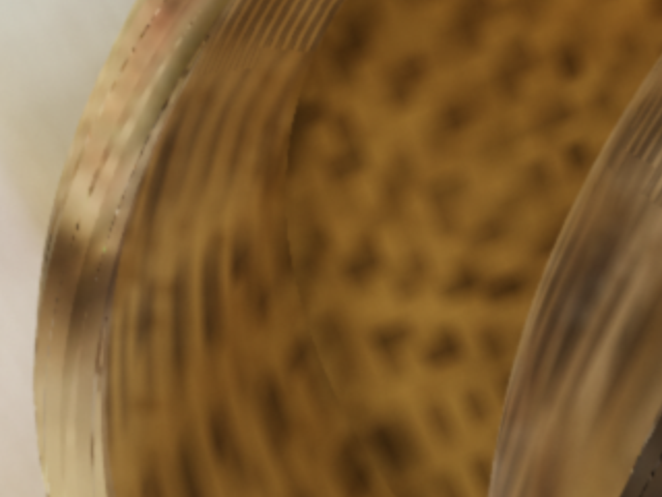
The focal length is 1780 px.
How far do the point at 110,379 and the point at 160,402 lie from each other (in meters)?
0.019

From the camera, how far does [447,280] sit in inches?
9.93

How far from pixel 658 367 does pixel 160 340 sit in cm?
8.2

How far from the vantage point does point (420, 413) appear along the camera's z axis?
0.853ft

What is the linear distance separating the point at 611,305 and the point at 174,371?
0.244ft

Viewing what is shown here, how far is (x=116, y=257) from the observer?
0.169m

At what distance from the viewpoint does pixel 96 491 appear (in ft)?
0.603

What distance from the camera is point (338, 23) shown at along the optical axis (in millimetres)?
235

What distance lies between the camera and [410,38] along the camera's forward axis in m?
0.239

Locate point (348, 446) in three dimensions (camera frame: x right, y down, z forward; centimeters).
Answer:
(0.3, 2.8, 25.7)

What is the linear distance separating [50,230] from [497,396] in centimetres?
10.8

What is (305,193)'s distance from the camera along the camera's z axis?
24.3 cm

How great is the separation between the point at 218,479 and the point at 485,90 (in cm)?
6.3

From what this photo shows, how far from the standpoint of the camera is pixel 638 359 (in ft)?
0.474

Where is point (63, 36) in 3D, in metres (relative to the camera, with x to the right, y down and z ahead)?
(-0.035, -0.028, 0.231)

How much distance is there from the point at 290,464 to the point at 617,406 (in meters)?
0.104

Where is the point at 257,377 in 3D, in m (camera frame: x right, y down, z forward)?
(-0.010, 0.017, 0.237)

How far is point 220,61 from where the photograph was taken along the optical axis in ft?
0.651
